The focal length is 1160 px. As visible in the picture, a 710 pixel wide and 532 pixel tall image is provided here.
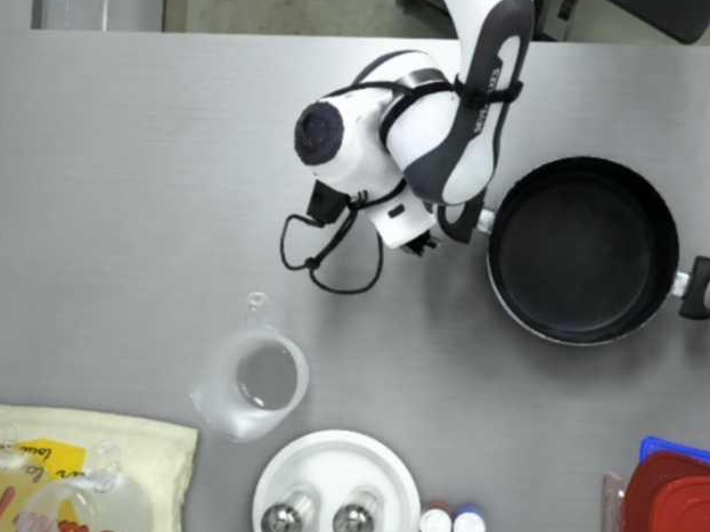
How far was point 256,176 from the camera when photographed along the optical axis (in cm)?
162.0

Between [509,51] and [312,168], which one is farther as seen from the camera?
[312,168]

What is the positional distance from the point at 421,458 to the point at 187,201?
1.585 ft

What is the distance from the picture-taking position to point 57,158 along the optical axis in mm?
1646

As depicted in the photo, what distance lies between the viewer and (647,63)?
1588 mm

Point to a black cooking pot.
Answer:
[579,252]

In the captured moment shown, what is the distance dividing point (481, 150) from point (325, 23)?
146.2 centimetres

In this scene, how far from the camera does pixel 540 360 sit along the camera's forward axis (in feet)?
5.151

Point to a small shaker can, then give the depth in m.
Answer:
[473,515], 1.474 m

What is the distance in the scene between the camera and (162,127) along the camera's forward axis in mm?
1637

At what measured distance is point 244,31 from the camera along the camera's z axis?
101.53 inches

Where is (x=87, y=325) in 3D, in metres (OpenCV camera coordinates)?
(-0.376, 0.083, 1.624)

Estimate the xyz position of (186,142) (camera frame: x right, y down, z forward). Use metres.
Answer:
(-0.238, -0.174, 1.632)

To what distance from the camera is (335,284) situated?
1600 millimetres

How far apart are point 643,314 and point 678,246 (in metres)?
0.114

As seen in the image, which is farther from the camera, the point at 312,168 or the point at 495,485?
the point at 495,485

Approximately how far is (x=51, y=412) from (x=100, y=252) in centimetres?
23.4

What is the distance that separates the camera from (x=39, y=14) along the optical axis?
1.694m

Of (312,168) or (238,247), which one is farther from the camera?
(238,247)

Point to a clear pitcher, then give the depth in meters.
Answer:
(256, 378), 1.591 meters
